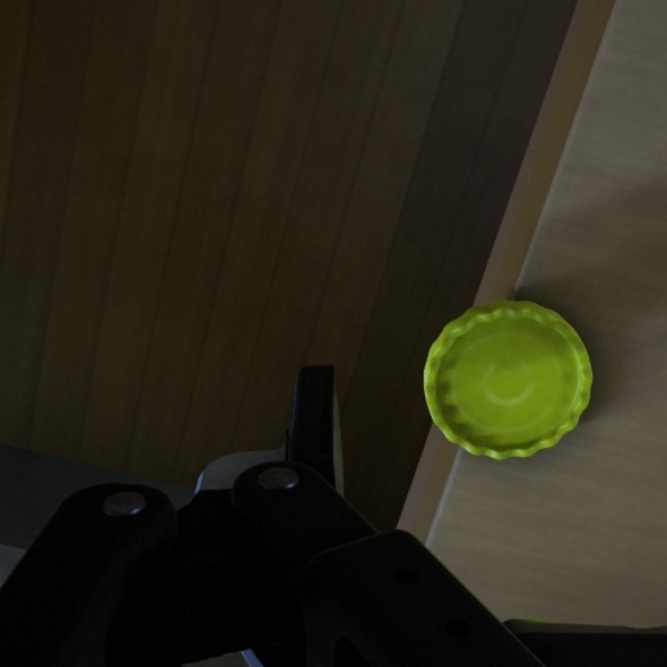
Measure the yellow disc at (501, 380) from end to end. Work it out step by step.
Actual size ≈ 3.2 cm
Opposite edges: (427, 402), (588, 356)
Size in pixels = sqrt((588 - 427)^2 + (402 - 356)^2) = 167 px
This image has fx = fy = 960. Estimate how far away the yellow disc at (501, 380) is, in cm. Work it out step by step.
Distance from the camera = focal length * actual size / size in pixels = 960 * 3.2 / 167 = 18.4 cm
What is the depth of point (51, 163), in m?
0.912
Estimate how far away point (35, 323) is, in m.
0.980
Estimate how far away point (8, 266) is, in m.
0.954
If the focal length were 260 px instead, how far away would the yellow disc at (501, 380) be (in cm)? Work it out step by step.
Distance from the camera = focal length * actual size / size in pixels = 260 * 3.2 / 167 = 5.0 cm
